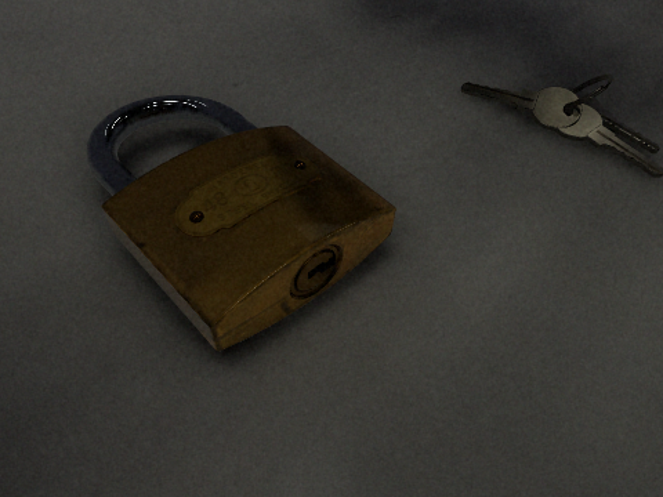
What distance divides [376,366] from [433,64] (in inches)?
5.34

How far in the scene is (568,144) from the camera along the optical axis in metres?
0.153

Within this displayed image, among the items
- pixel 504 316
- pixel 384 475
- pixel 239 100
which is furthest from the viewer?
pixel 239 100

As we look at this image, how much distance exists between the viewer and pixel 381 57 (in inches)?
7.25

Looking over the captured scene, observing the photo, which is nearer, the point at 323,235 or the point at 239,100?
the point at 323,235

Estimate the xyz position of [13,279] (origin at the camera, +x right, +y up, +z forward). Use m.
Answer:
(-0.065, -0.007, 0.107)

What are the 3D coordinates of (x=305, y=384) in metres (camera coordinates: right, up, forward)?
(-0.004, -0.027, 0.092)

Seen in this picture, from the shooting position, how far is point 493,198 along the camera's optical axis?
132mm

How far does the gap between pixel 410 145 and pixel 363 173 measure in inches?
0.85

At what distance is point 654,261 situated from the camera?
11.8cm

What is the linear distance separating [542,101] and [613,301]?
8.5cm

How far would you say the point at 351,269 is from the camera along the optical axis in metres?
0.109

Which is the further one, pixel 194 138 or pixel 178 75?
pixel 178 75

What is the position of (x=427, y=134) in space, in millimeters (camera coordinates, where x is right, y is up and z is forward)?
(32, 37, 151)

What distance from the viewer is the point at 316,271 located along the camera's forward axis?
9.8 centimetres

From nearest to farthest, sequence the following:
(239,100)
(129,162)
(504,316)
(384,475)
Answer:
1. (384,475)
2. (504,316)
3. (129,162)
4. (239,100)

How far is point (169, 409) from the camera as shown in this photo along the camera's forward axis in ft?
0.291

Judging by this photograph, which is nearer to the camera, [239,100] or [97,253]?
[97,253]

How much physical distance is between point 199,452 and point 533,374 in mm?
67

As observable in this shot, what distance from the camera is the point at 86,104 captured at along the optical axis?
150 millimetres

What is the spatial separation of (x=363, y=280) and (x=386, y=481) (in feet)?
0.145

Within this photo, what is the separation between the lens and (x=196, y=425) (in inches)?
3.41

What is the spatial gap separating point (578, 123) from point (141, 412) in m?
0.157
